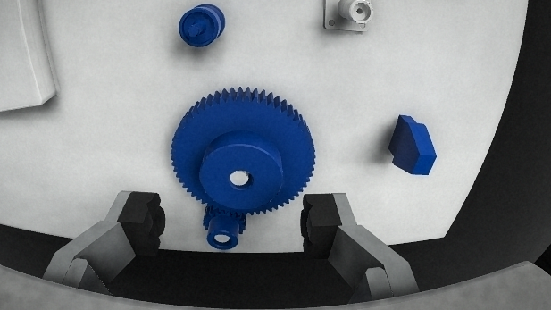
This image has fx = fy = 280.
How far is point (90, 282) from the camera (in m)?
0.06
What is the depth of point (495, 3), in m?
0.08
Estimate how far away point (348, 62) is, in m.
0.10
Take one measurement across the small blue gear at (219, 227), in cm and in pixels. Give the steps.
Physical size ≈ 2.2 cm
Endpoints: (202, 224), (242, 233)
Apparent size = sqrt((242 - 202)^2 + (233 - 224)^2) = 41 px
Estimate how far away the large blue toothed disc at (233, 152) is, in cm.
11.8
